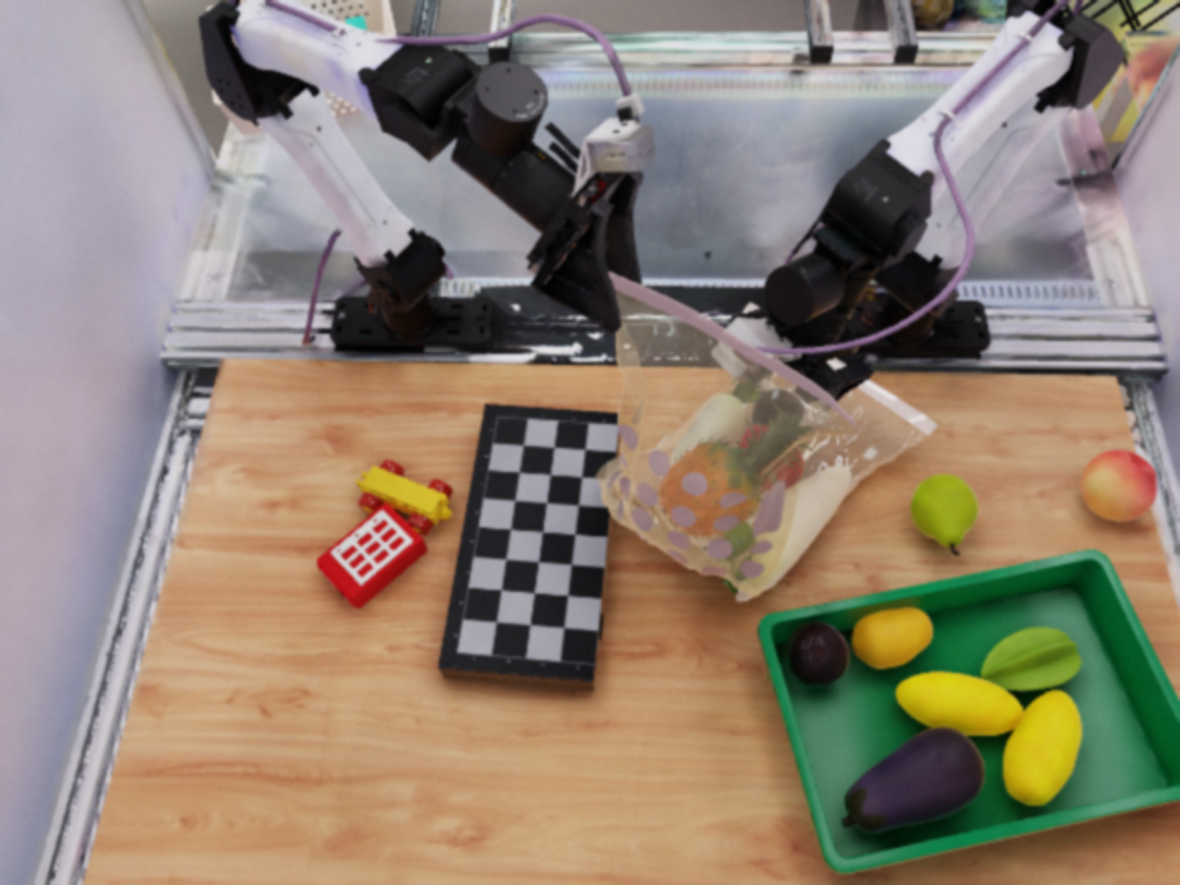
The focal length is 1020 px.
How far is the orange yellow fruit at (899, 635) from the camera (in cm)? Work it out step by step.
True span ≈ 8.2 cm
Opposite edges: (851, 646), (932, 629)
Span in pixels = √((932 - 851)² + (646 - 629)²) = 83 px
Depth = focal length · true span / span in pixels = 1020 · 8.2 / 83 = 100.8 cm
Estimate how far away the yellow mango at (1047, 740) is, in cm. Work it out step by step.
True span ≈ 11.2 cm
Opposite edges: (1018, 800), (1069, 697)
Span in pixels = √((1069 - 1018)² + (800 - 697)²) = 115 px
Depth = focal length · true span / span in pixels = 1020 · 11.2 / 115 = 99.3 cm
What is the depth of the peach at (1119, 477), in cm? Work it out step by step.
True span ≈ 7.7 cm
Opposite edges: (1119, 449), (1119, 521)
Span in pixels = 521 - 449 = 72 px
Depth = focal length · true span / span in pixels = 1020 · 7.7 / 72 = 109.1 cm
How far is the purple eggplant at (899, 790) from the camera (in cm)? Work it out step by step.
True span ≈ 14.2 cm
Opposite edges: (840, 820), (979, 751)
Span in pixels = √((979 - 840)² + (820 - 751)²) = 155 px
Depth = focal length · true span / span in pixels = 1020 · 14.2 / 155 = 93.4 cm
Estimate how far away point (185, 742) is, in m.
1.044
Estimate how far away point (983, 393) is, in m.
1.218
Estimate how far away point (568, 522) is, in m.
1.110
